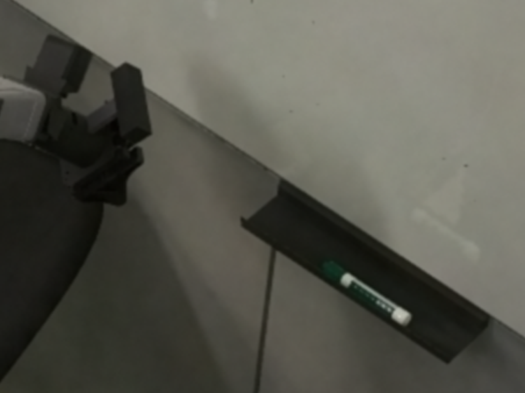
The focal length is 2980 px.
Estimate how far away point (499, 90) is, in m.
3.188
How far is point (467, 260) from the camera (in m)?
3.391
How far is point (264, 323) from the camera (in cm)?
374.5
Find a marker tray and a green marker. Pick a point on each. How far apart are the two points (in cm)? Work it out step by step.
Marker tray: pixel (420, 295), depth ~ 345.6 cm
Green marker: pixel (395, 313), depth ~ 341.2 cm
Difference across the image ~ 3.6 cm
Depth difference = 345.6 - 341.2 = 4.4 cm
Straight-line distance = sqrt(difference across the image**2 + depth difference**2) = sqrt(3.6**2 + 4.4**2) = 5.7 cm
